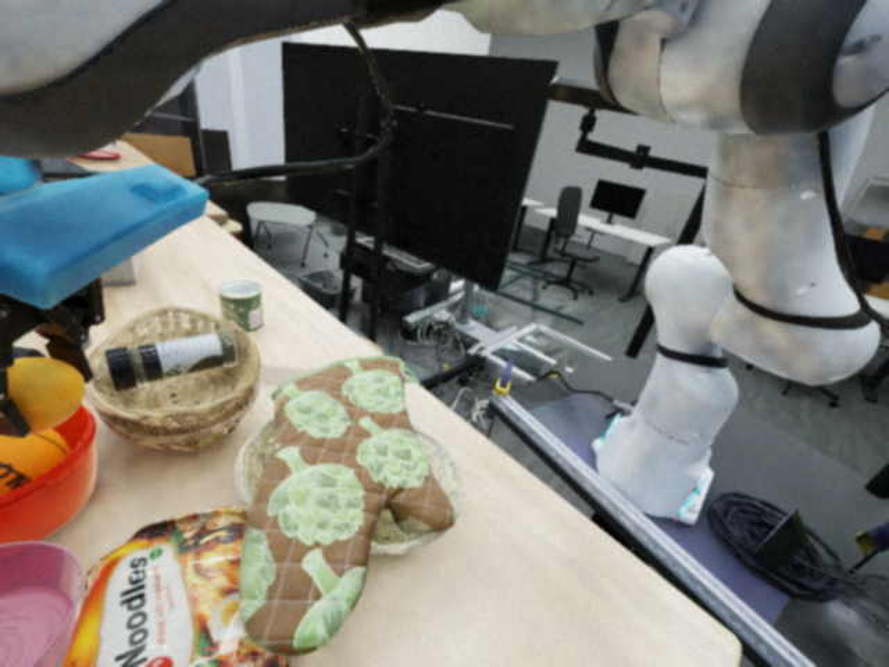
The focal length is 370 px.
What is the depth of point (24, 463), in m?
0.309
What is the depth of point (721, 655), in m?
0.342
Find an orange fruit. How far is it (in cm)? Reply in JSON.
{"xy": [43, 395], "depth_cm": 27.0}
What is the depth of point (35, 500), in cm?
29.7
